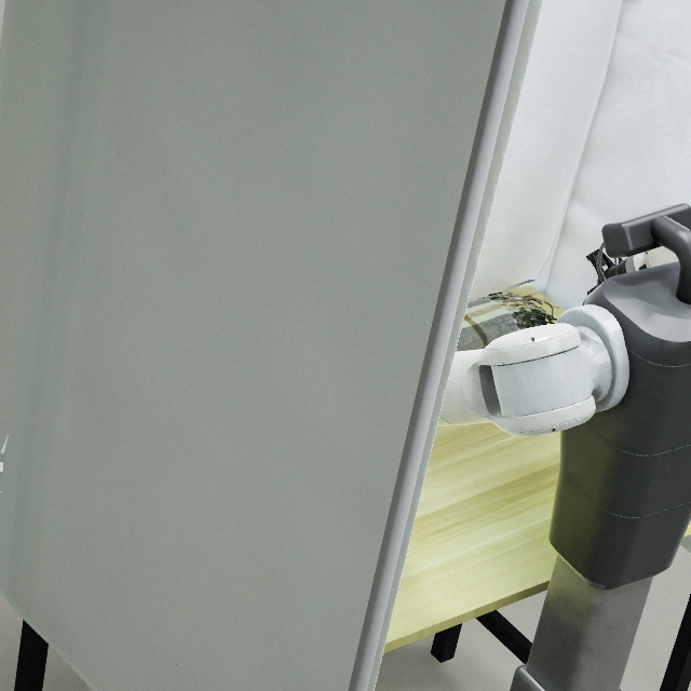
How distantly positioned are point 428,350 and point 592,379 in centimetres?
44.6

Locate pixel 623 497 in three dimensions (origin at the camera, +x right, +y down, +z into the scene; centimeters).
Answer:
(35.0, 19.1, 307.6)

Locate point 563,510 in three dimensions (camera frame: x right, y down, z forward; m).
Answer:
(0.283, 0.214, 3.181)

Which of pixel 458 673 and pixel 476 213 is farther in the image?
pixel 458 673

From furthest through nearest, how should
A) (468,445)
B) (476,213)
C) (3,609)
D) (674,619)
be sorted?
(674,619), (3,609), (468,445), (476,213)

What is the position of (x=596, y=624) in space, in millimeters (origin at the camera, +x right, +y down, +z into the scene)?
(332, 369, 3237)

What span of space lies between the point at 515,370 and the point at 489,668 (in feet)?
4.987

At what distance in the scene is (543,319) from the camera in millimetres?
3815

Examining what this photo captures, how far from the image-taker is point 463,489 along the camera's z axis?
350.8 centimetres

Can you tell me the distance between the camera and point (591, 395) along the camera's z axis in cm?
296.3

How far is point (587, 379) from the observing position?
294.9 centimetres

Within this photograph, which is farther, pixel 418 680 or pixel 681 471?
pixel 418 680

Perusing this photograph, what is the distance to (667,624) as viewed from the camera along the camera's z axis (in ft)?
14.856

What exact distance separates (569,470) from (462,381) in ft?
0.756

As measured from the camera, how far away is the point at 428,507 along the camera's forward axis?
345.8 centimetres

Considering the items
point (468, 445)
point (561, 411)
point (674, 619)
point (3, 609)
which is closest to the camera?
point (561, 411)

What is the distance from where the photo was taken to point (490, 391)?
3.010 metres

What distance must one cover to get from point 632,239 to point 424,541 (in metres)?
0.610

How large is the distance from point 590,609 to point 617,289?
1.538 feet

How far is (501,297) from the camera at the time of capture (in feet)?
12.617

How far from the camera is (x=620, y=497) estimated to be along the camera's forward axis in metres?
3.078

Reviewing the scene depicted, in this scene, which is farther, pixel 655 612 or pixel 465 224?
pixel 655 612

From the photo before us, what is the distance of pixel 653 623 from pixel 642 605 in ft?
4.174
